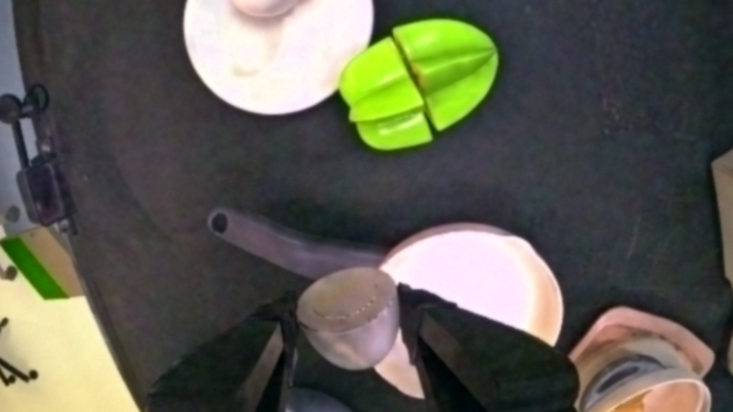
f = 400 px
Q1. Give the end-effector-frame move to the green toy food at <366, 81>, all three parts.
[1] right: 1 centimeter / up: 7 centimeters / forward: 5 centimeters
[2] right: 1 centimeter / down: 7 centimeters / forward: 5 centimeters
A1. [1]

